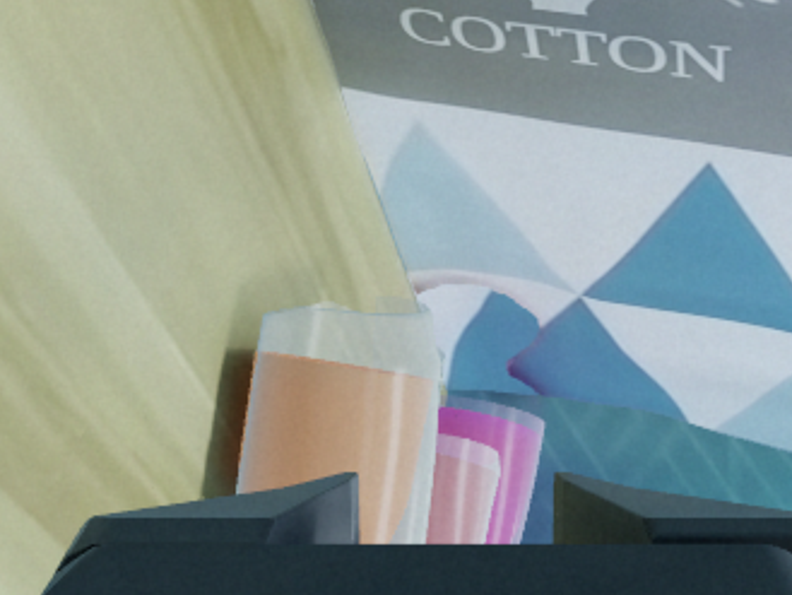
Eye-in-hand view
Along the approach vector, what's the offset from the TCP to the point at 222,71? Approx. 36 cm
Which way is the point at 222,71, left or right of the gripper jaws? Left
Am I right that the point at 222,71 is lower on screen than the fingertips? No
